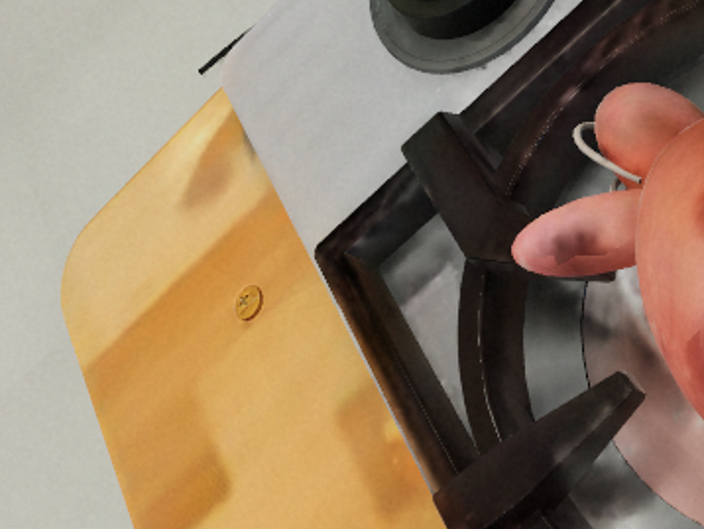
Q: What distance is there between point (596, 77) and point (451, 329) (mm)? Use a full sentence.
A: Measured point to point, point (596, 77) and point (451, 329) are 55 millimeters apart.
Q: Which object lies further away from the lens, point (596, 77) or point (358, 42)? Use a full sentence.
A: From the camera's viewpoint, the farther of point (596, 77) and point (358, 42) is point (358, 42).
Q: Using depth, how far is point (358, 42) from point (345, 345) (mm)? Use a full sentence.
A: Point (358, 42) and point (345, 345) are 67 millimeters apart.
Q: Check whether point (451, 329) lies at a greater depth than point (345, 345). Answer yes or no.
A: No.
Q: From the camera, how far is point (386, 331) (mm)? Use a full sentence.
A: Point (386, 331) is at a depth of 212 millimeters.
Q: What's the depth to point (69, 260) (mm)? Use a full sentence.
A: Relative to the camera, point (69, 260) sits at a depth of 319 millimeters.
